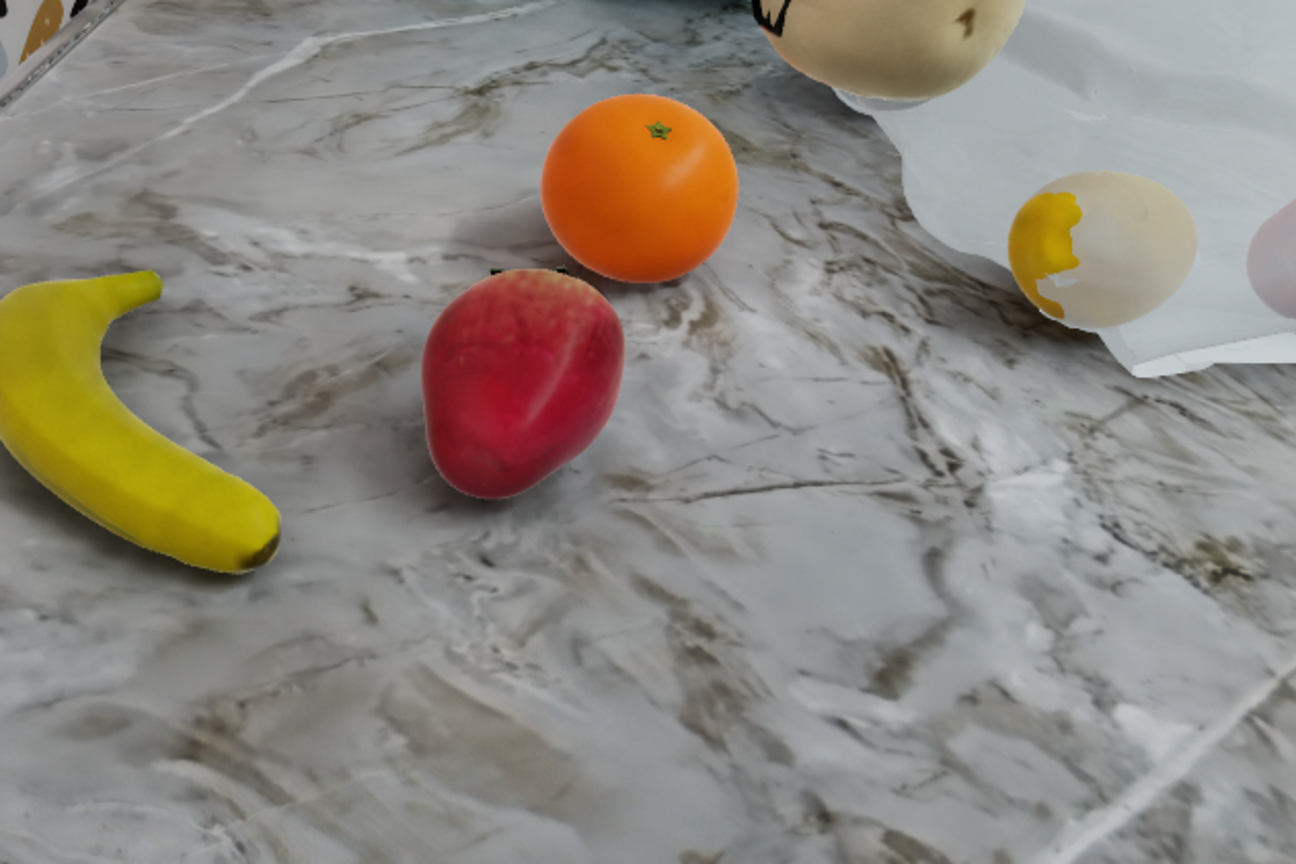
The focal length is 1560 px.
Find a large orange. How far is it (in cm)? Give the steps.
Location: (654, 204)
Opposite edges: (540, 188), (737, 188)
Size in the image = 737 - 540 = 197 px
Real size ~ 7.0 cm
Depth = focal length * real size / size in the image = 1560 * 7.0 / 197 = 55.4 cm
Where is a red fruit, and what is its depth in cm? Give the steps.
Location: (487, 417)
Opposite edges: (421, 386), (621, 380)
Size in the image = sqrt((621 - 421)**2 + (386 - 380)**2) = 200 px
Real size ~ 5.9 cm
Depth = focal length * real size / size in the image = 1560 * 5.9 / 200 = 46.0 cm
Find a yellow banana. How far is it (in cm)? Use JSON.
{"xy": [167, 516], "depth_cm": 40.7}
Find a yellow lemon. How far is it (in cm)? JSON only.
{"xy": [1027, 237], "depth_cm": 52.7}
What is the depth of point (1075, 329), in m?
0.548
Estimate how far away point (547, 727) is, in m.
0.373
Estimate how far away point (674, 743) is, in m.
0.370
